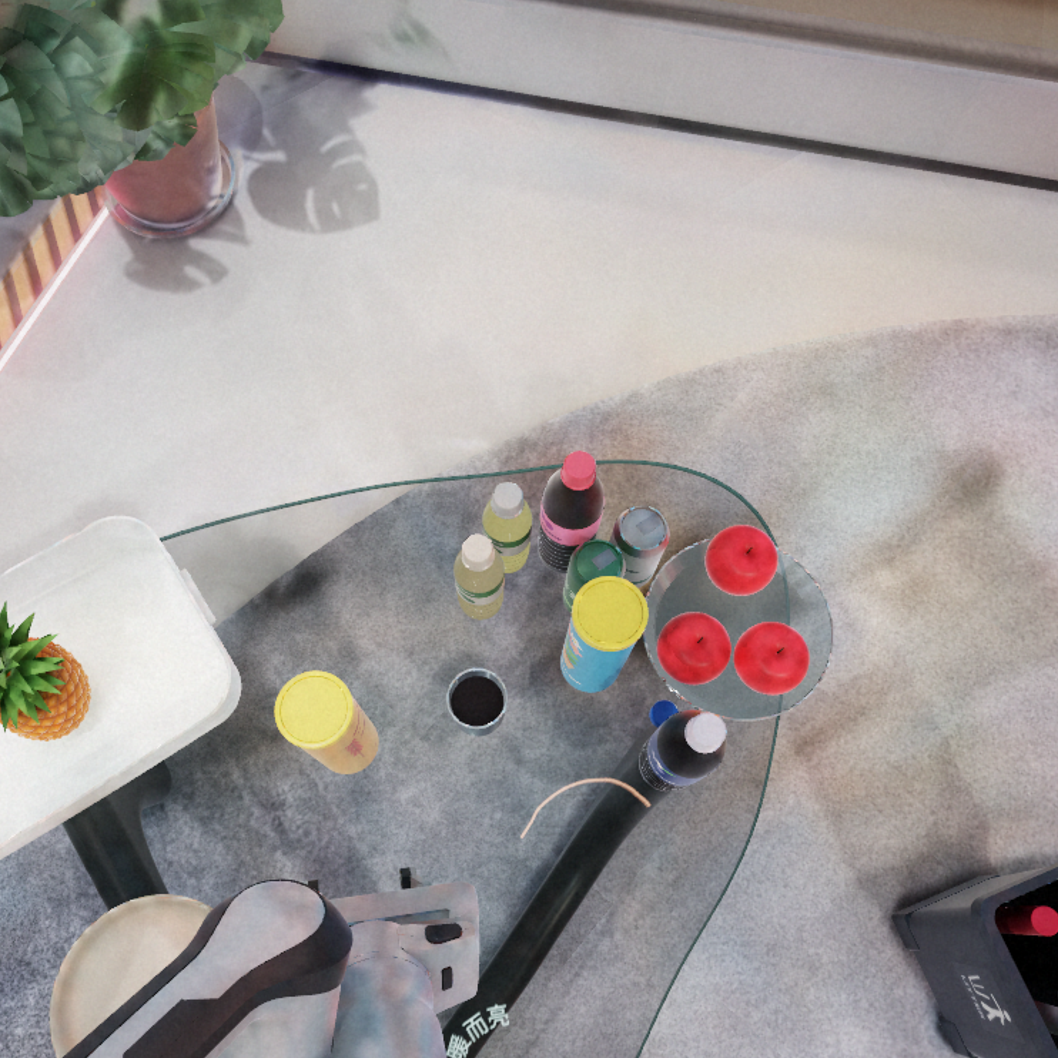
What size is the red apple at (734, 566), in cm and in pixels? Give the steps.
True size: about 7.5 cm
Edges: (716, 585), (766, 534)
Size in the image = sqrt((766 - 716)^2 + (585 - 534)^2) = 71 px
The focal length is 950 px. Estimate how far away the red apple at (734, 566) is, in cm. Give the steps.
Distance = focal length * true size / size in the image = 950 * 7.5 / 71 = 100.4 cm
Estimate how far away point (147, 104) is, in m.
1.025
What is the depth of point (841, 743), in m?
1.396
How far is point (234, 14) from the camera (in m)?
1.220
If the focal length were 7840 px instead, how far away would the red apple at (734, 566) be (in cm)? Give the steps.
Distance = focal length * true size / size in the image = 7840 * 7.5 / 71 = 828.2 cm
